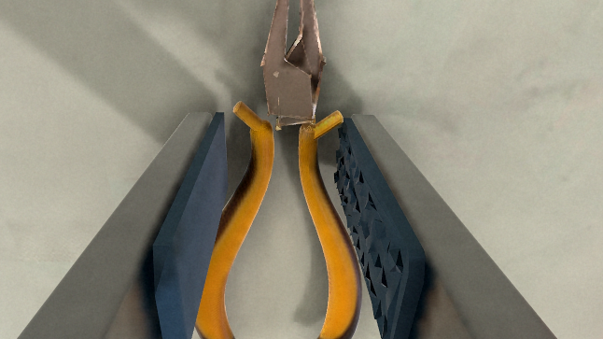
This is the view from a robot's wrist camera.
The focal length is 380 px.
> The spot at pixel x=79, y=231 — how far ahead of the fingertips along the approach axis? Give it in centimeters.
0.6
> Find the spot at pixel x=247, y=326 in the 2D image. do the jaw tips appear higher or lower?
Higher.
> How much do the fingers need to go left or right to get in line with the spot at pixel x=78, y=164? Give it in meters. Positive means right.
-0.055
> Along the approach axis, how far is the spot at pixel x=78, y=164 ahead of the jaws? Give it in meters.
0.006
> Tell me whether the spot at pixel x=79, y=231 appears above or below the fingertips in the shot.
Below.
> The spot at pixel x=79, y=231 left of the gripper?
Yep.
